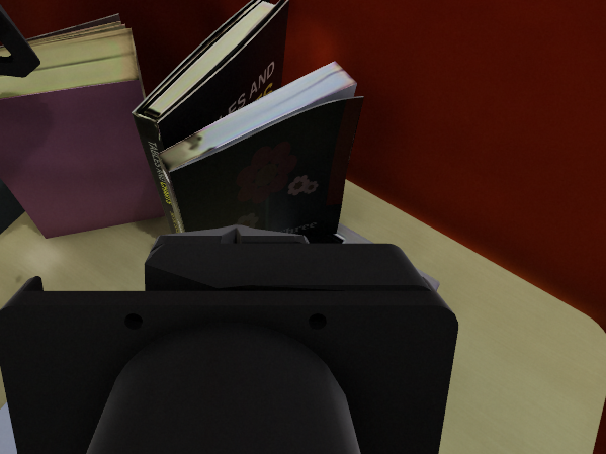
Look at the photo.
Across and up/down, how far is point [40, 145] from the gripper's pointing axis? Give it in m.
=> left 0.154 m; up 0.010 m
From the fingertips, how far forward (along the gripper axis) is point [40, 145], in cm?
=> 14.3 cm
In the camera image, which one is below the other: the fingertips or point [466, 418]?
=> point [466, 418]
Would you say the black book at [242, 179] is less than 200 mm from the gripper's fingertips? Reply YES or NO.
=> YES
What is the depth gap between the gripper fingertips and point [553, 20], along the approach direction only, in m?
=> 0.092 m
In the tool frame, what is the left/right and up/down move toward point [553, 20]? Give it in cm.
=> right 18.6 cm; up 9.8 cm
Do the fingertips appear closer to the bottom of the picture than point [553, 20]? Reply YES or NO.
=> YES
